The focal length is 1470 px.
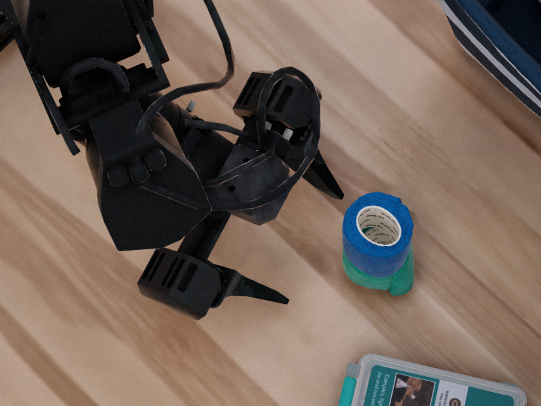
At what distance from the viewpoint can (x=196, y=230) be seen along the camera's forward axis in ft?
3.234

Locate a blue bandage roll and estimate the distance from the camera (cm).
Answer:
(384, 264), 96.7 cm

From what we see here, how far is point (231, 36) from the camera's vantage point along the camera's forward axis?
3.651ft

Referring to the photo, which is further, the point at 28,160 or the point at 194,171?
the point at 28,160

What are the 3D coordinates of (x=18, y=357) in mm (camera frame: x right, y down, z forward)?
(-183, 112, 1061)

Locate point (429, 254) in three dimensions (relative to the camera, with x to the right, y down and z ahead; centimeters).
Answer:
(11.5, 3.7, 106.5)

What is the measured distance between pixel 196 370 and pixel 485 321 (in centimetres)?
21.0

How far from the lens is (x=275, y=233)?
1074mm

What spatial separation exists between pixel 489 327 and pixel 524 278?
44mm

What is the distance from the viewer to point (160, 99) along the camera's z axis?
33.89 inches

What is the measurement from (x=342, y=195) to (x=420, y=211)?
0.210 ft

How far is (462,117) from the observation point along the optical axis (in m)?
1.089

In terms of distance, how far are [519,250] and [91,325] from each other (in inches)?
12.39

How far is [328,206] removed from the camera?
1.077 meters

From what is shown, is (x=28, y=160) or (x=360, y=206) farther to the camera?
(x=28, y=160)

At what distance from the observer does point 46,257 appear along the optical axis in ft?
3.536

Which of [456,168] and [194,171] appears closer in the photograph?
[194,171]

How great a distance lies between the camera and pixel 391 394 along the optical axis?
99.6 centimetres
